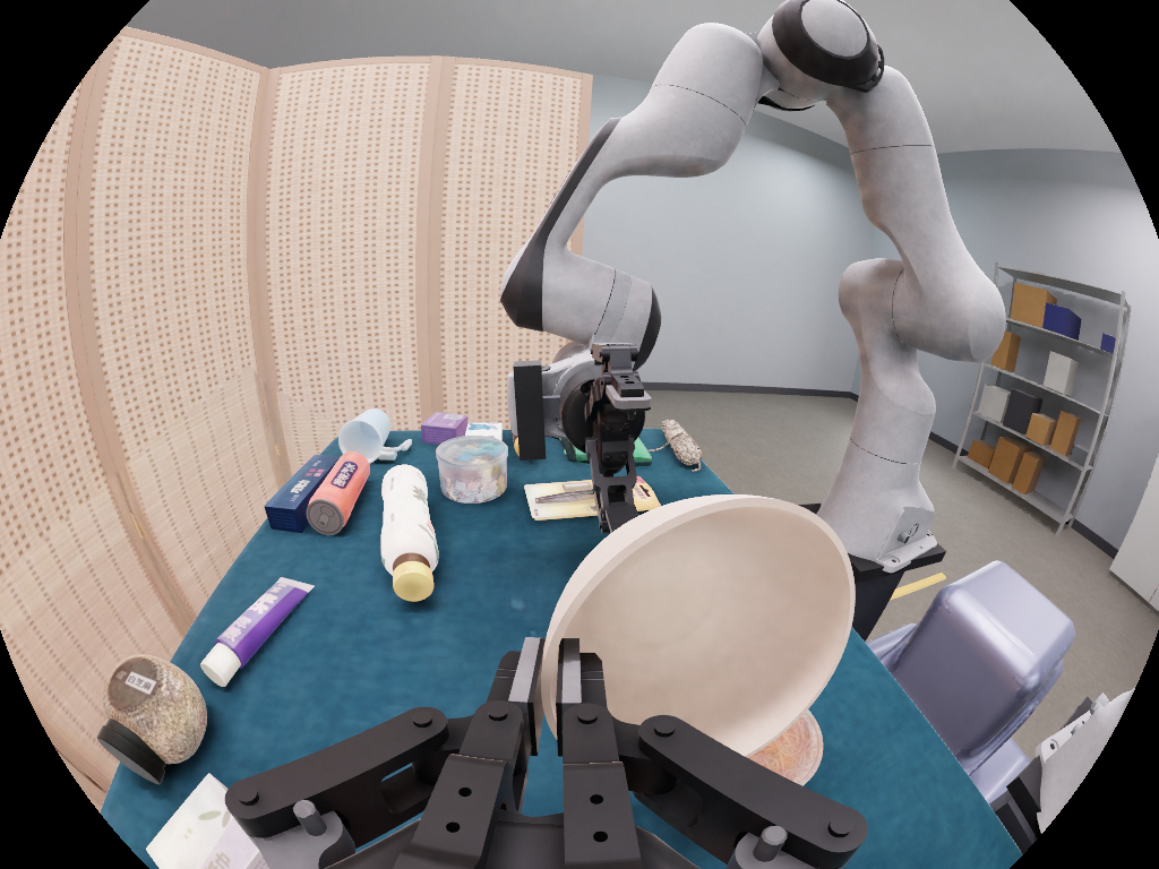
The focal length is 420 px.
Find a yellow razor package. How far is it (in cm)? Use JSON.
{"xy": [575, 504], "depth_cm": 58.7}
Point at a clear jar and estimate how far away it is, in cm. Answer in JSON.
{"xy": [461, 491], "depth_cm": 57.1}
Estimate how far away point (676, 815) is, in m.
0.069
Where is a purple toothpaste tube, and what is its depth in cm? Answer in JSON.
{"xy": [286, 595], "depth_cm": 34.8}
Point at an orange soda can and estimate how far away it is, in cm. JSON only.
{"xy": [328, 497], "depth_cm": 46.2}
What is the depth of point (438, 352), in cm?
112.1
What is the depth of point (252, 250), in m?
0.811
